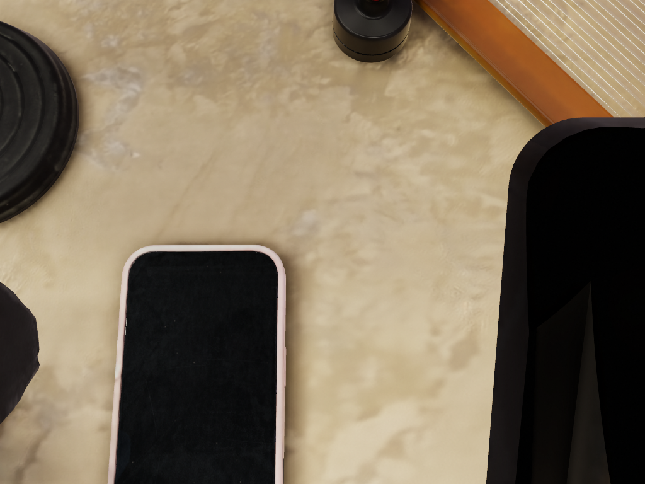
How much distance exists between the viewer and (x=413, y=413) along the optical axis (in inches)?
11.41

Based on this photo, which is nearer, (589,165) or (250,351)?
(589,165)

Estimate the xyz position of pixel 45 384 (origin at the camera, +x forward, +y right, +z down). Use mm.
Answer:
(293, -129, 66)

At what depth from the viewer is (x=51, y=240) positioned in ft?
1.02

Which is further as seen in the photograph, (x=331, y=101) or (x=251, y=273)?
(x=331, y=101)

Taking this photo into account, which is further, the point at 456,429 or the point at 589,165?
the point at 456,429

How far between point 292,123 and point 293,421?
148 millimetres

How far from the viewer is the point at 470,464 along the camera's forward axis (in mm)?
284

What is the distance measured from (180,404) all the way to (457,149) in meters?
0.18

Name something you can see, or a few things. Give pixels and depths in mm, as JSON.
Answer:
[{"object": "phone", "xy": [165, 425], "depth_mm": 276}]

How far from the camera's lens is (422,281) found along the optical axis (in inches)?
11.99

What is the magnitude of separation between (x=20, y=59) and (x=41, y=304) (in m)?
0.12

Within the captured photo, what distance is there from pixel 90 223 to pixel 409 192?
0.16 meters

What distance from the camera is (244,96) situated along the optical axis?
0.33 m

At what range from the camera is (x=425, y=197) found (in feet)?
1.03

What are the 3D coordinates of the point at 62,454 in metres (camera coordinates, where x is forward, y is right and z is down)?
(0.286, -0.118, 0.097)

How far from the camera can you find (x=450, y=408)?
290mm

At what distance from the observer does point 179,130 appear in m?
0.32
